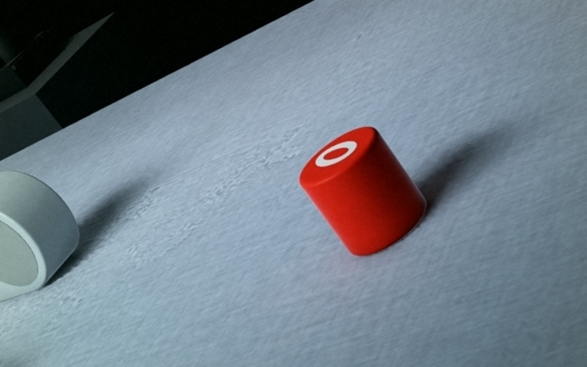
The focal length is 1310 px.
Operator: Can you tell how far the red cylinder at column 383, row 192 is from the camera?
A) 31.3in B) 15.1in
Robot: B) 15.1in
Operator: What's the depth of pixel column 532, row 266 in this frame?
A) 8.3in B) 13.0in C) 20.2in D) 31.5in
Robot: B) 13.0in
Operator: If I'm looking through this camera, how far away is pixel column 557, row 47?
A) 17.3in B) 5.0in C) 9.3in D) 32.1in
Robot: A) 17.3in
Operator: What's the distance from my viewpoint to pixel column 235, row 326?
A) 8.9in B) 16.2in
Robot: B) 16.2in
